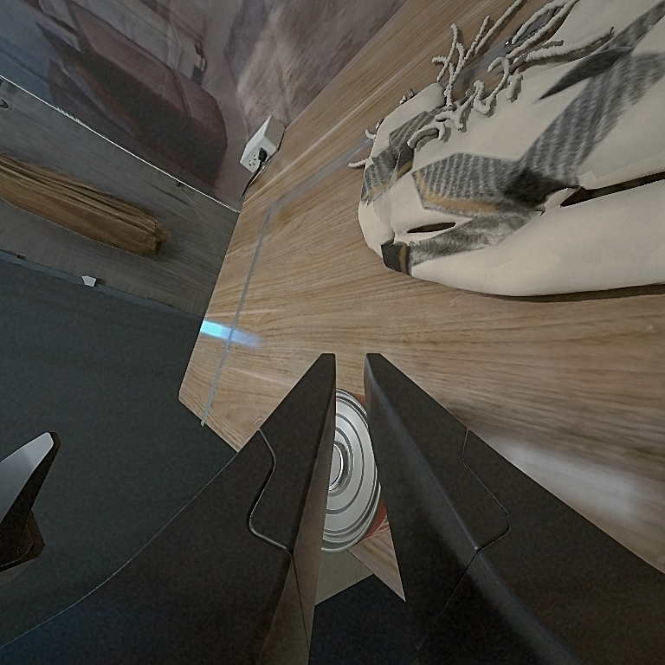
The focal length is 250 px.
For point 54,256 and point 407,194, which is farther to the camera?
point 54,256

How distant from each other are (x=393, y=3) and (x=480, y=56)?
300 mm

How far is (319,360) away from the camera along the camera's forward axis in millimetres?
67

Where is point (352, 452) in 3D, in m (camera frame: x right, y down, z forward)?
(0.009, 0.054, 0.114)

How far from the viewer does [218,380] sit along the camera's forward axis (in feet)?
1.604

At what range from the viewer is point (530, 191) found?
149 mm

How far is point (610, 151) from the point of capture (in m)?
0.120

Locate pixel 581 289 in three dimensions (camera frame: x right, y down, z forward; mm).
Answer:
(130, -22, 133)

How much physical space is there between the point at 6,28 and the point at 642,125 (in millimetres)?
1114

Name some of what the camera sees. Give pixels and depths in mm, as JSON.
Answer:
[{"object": "white power outlet box", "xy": [253, 151], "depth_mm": 672}]

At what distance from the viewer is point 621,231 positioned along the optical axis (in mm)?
121

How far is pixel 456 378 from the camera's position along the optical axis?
185 millimetres

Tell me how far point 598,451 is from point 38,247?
2.027m

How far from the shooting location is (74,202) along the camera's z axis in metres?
1.271

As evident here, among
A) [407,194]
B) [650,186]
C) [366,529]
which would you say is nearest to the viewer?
[366,529]

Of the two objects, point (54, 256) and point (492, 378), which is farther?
point (54, 256)

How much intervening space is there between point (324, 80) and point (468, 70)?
416 millimetres

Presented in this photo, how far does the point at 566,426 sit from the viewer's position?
0.138 m
